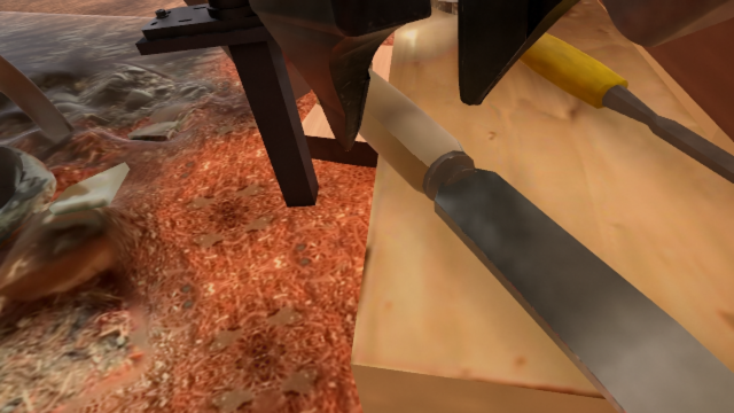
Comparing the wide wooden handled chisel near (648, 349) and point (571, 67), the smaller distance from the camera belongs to the wide wooden handled chisel near (648, 349).
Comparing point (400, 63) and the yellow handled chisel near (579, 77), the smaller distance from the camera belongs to the yellow handled chisel near (579, 77).
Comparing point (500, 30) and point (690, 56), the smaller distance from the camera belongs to point (500, 30).
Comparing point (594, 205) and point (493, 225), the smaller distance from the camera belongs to point (493, 225).
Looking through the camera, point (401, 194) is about 19.0 centimetres away.
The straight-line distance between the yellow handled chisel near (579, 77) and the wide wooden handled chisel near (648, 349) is 16.6 centimetres.
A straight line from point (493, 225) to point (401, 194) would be 5.6 centimetres long.
